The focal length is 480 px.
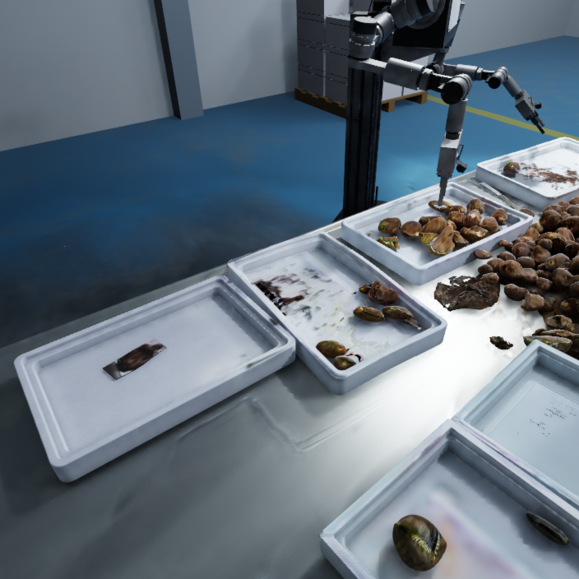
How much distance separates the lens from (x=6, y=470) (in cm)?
79.1

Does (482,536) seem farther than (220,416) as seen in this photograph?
No

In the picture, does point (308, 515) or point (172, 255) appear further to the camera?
point (172, 255)

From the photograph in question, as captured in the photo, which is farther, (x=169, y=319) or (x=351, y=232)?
(x=351, y=232)

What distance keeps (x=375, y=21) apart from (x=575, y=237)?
78.9 centimetres

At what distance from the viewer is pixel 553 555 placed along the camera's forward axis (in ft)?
2.09

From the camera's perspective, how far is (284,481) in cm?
75.9

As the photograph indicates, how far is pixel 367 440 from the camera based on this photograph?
32.12 inches

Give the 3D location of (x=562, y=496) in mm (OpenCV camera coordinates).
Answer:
(390, 295, 677)

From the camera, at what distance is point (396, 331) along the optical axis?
1.01m

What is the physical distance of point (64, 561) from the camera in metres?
0.67

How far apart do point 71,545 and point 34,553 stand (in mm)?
50

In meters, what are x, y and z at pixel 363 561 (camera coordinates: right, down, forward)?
(0.099, 0.366, 0.640)

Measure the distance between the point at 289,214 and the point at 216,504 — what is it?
2549mm

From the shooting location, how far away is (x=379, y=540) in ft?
2.17

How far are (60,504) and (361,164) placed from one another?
177.2 cm

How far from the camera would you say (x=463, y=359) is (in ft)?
3.15
